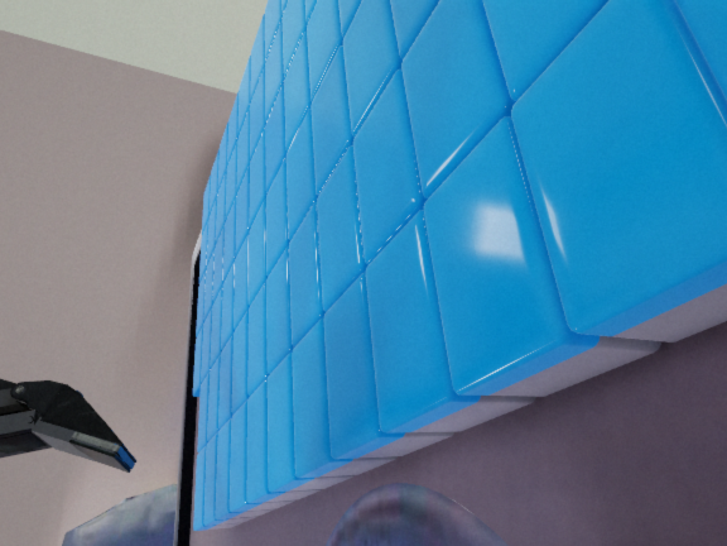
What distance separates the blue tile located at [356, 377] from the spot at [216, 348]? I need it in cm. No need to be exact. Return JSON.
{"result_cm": 24}
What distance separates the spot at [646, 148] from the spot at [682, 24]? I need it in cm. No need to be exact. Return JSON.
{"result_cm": 2}
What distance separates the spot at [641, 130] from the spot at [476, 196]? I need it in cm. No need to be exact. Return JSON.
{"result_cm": 4}
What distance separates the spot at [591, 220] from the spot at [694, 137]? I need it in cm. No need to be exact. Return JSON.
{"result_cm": 2}
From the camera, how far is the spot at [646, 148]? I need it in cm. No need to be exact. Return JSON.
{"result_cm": 8}
